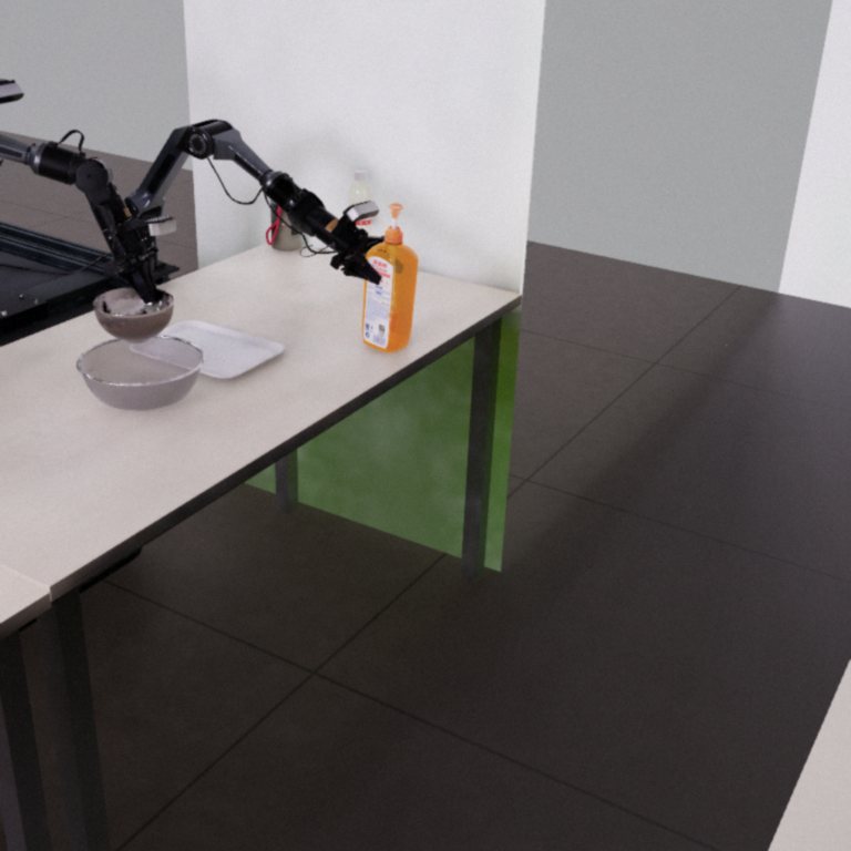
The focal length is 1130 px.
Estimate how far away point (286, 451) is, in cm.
191.3
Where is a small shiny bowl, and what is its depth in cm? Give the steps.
Location: (129, 306)
Endpoints: (95, 315), (172, 315)
Span in pixels = 172 − 95 = 77 px
Physical span ≈ 12.7 cm
Depth = focal length × physical span ÷ span in pixels = 1130 × 12.7 ÷ 77 = 186.4 cm
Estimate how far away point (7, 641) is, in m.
1.51
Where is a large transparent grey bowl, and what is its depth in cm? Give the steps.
Location: (139, 388)
Endpoints: (83, 378), (200, 368)
Span in pixels = √((200 − 83)² + (378 − 368)²) = 117 px
Physical span ≈ 19.7 cm
Depth = focal length × physical span ÷ span in pixels = 1130 × 19.7 ÷ 117 = 190.3 cm
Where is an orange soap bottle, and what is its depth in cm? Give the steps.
Location: (390, 327)
Endpoints: (386, 352), (393, 242)
Span in pixels = √((393 − 386)² + (352 − 242)²) = 110 px
Physical span ≈ 21.8 cm
Depth = focal length × physical span ÷ span in pixels = 1130 × 21.8 ÷ 110 = 223.9 cm
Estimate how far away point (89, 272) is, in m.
2.58
